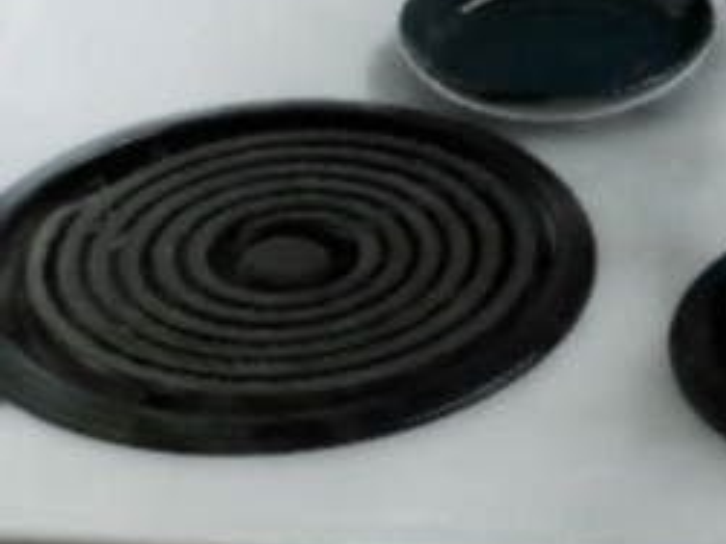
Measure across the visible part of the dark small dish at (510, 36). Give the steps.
Actual size ~ 13.0 cm
Edges: (396, 31), (714, 31)
Apparent size = 714 - 396 = 318 px
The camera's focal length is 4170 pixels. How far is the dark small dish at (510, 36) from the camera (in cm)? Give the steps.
Distance from the camera = focal length * actual size / apparent size = 4170 * 13.0 / 318 = 170.5 cm
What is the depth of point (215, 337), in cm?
153.6
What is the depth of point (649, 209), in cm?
163.6
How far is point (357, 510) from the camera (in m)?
1.463
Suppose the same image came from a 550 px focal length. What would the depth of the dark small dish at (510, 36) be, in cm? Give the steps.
Distance from the camera = focal length * actual size / apparent size = 550 * 13.0 / 318 = 22.5 cm
